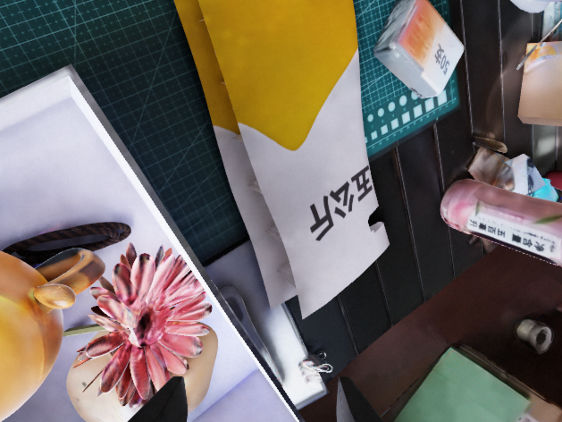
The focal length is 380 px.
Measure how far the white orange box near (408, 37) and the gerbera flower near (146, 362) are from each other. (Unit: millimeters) 319 mm.
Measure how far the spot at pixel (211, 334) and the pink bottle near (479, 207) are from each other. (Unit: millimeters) 307 mm.
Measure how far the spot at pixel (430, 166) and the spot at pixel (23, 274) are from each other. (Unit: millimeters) 389 mm.
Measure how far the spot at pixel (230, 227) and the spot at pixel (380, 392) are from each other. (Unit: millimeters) 1257 mm.
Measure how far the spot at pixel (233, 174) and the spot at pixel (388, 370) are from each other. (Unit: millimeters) 1247 mm.
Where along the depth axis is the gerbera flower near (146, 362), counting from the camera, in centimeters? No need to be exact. 24 cm.
